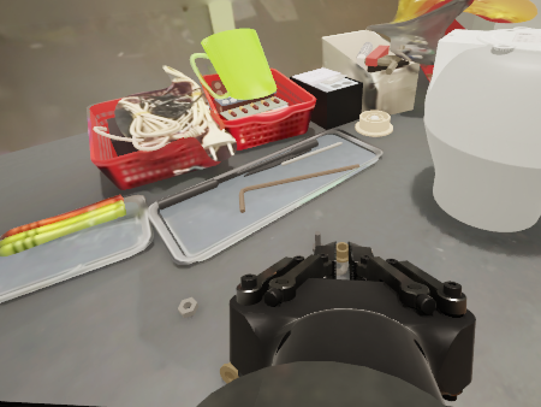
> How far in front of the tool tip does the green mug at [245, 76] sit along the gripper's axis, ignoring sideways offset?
8 inches
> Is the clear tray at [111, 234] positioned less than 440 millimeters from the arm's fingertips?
yes
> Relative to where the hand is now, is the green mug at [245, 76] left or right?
left
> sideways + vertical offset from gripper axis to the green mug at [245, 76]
5 inches to the left, then 7 inches up
